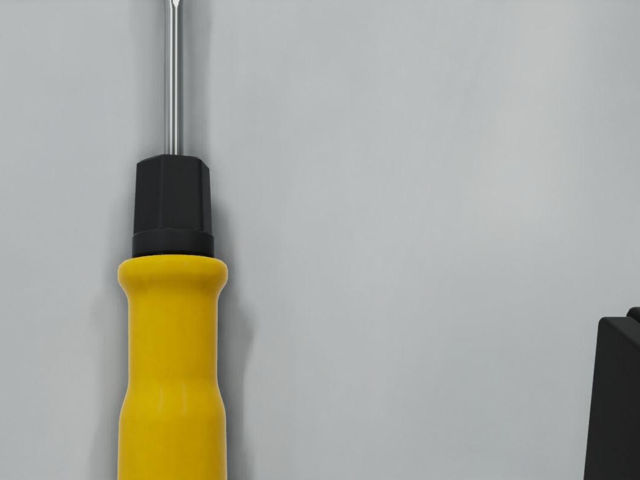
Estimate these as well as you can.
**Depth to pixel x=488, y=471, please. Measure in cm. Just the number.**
14.1

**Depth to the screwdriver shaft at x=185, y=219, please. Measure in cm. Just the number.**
12.6

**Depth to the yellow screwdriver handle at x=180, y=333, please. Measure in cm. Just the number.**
12.0

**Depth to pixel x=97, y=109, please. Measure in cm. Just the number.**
14.3

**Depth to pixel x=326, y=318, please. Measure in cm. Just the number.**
14.2

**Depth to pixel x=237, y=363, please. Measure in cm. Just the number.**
13.7

